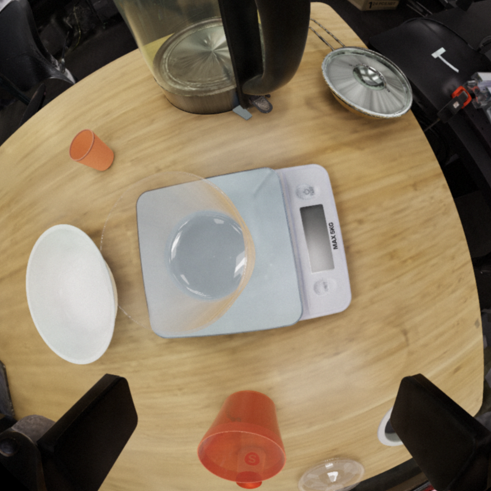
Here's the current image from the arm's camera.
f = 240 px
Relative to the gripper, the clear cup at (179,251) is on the left.
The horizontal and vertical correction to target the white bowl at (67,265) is twenty-five centimetres left and one centimetre up.
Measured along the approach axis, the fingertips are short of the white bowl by seventeen centimetres.
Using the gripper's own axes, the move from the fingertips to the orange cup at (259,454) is zero centimetres left, seventeen centimetres down and ten centimetres forward.
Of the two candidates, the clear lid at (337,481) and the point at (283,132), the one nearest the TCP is the point at (283,132).
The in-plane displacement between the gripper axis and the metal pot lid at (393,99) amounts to sixteen centimetres right and twenty-one centimetres up.
